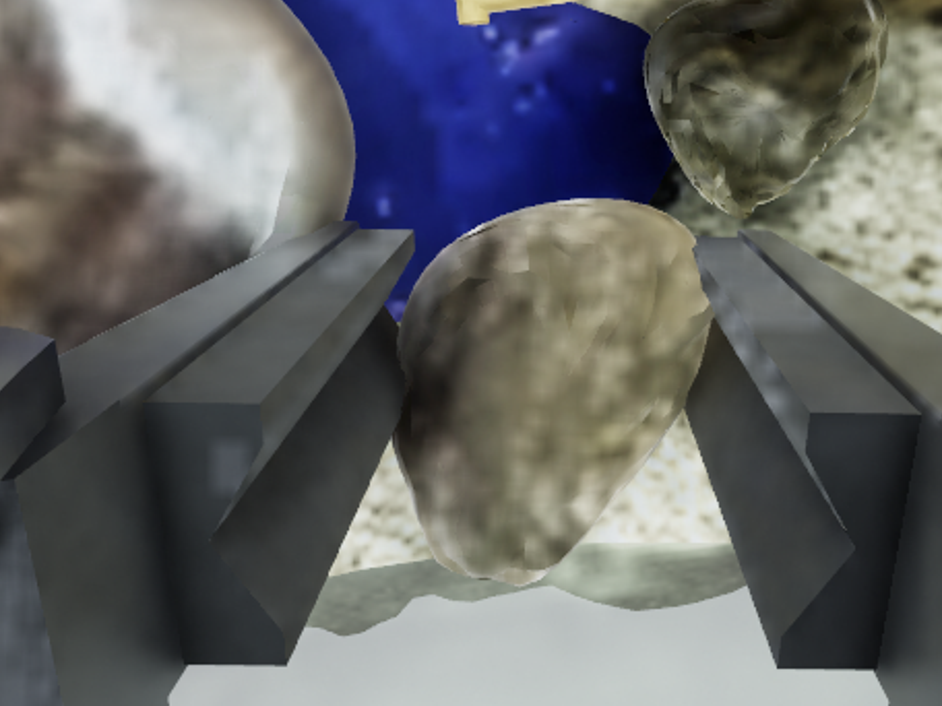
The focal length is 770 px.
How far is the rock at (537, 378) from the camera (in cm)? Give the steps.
Physical size ≈ 5.1 cm
Opposite edges: (472, 577), (598, 198)
Size in the image = √((598 - 472)² + (577 - 198)²) = 399 px
Distance = focal length · physical size / size in the image = 770 · 5.1 / 399 = 9.8 cm
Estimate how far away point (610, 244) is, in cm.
9.1
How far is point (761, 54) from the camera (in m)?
0.102
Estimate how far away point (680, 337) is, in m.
0.092
